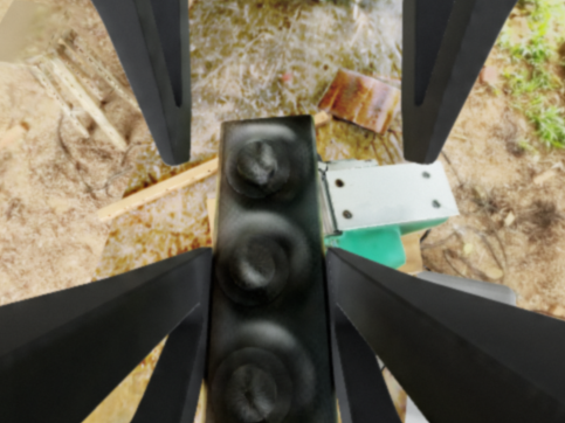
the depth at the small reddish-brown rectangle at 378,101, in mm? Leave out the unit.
599

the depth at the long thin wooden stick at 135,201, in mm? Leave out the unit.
521

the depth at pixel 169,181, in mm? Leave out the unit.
533

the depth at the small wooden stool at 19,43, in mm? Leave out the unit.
1045

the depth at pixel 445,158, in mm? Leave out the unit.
1438

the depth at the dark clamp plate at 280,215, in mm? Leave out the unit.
78

